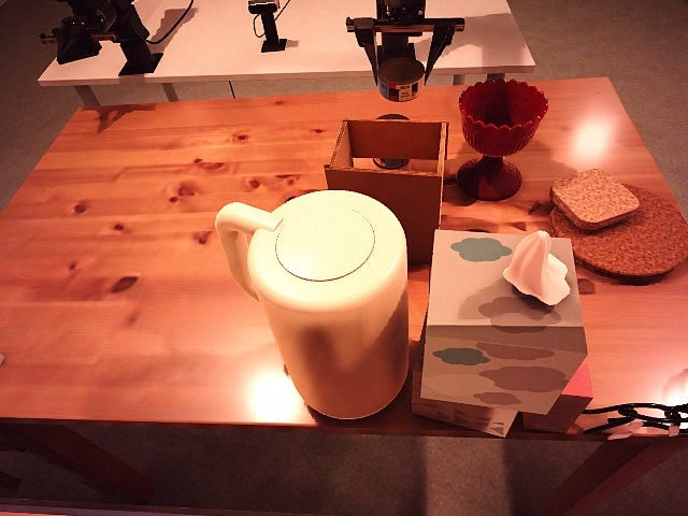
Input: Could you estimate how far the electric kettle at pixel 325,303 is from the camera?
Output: 0.375m
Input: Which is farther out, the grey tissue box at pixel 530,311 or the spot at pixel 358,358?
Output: The spot at pixel 358,358
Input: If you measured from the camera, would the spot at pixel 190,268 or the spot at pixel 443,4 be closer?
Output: The spot at pixel 190,268
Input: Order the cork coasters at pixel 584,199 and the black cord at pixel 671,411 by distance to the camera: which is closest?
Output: The black cord
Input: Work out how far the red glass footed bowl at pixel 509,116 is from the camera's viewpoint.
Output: 0.760m
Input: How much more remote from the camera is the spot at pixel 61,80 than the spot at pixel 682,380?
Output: 0.610m
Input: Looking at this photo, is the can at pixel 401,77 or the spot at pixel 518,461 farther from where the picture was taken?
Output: The spot at pixel 518,461
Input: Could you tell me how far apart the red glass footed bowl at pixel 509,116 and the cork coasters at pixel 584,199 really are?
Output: 0.180m
